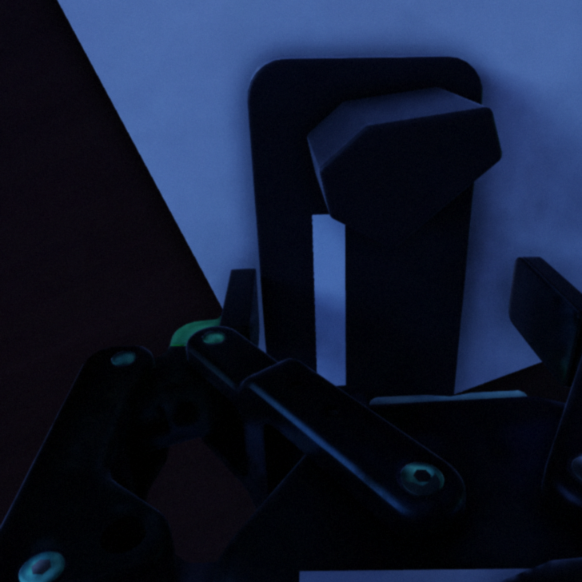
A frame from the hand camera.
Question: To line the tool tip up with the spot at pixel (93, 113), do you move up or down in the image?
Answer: up

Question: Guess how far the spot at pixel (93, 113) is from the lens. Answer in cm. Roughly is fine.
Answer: 15

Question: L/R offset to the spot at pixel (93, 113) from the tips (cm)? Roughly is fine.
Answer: 8 left

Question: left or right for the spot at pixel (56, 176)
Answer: left

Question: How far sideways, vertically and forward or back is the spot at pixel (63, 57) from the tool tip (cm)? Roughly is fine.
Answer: 9 left, 7 up, 1 forward

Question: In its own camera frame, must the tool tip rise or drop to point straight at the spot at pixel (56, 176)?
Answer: up

